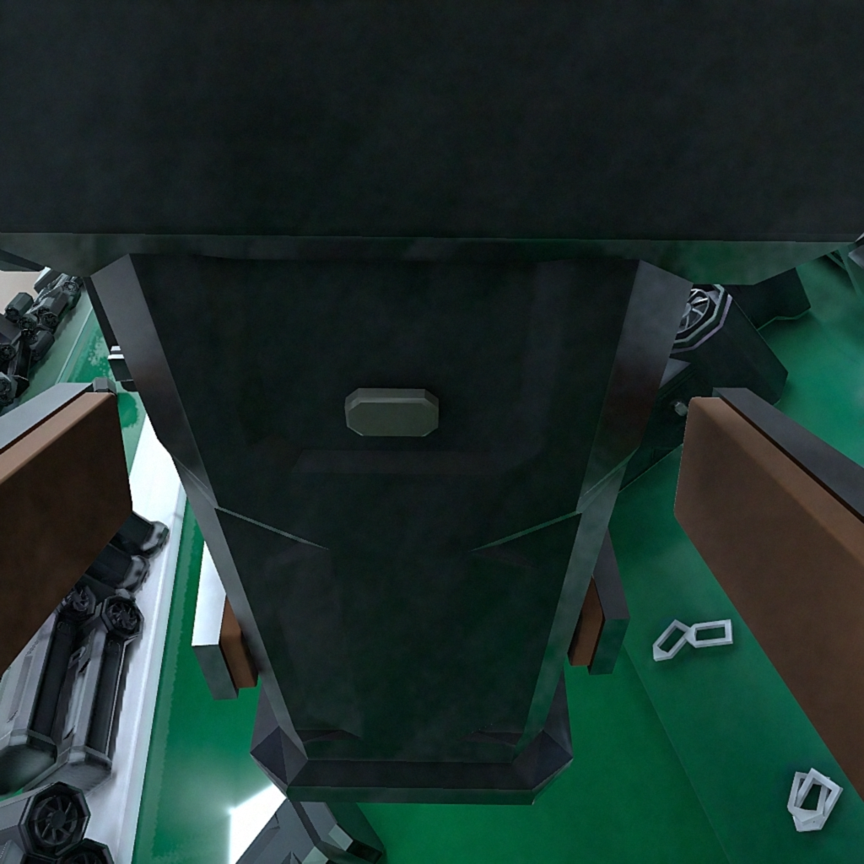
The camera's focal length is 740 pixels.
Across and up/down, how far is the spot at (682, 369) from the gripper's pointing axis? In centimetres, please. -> 11.8 centimetres to the right, 6.2 centimetres down
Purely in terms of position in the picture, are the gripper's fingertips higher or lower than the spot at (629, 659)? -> higher
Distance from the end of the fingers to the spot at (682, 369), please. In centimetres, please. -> 27.8 centimetres
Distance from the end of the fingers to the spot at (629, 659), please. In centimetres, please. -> 29.4 centimetres
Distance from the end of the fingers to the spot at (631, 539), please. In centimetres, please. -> 30.0 centimetres
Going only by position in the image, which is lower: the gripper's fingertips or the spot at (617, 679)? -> the spot at (617, 679)
